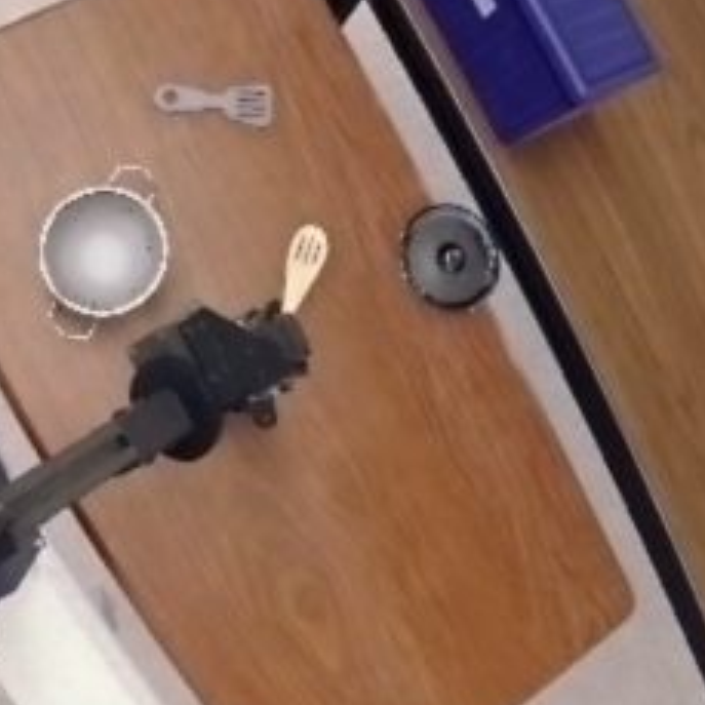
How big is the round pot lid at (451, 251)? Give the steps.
Real size ≈ 9.9 cm
Edges: (451, 203), (451, 313)
Size in pixels = 313 - 203 = 110 px
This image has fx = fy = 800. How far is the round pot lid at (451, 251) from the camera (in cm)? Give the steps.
Depth = focal length × real size / size in pixels = 800 × 9.9 / 110 = 72.0 cm
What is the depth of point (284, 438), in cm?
63.9
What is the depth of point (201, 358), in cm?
36.6
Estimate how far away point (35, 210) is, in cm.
56.1
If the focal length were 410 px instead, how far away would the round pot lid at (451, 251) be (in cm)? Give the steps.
Depth = focal length × real size / size in pixels = 410 × 9.9 / 110 = 36.9 cm
